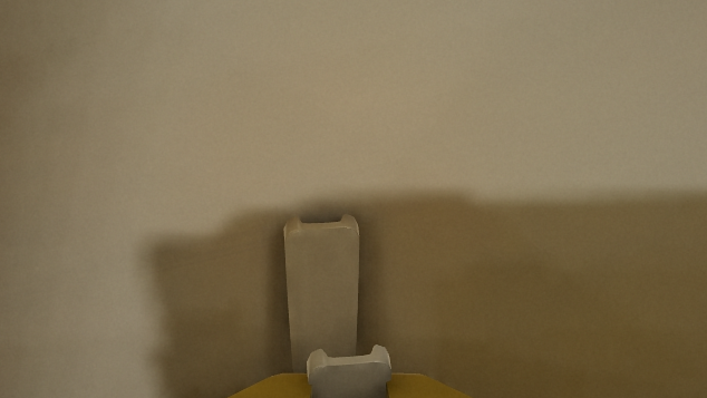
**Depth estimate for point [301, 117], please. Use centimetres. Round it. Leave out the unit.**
12

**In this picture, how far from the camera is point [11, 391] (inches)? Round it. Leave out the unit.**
6

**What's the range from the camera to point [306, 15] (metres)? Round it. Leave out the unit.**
0.11

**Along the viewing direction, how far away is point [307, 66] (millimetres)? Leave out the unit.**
110

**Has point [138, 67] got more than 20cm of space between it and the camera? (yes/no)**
no

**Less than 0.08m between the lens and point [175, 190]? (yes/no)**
no

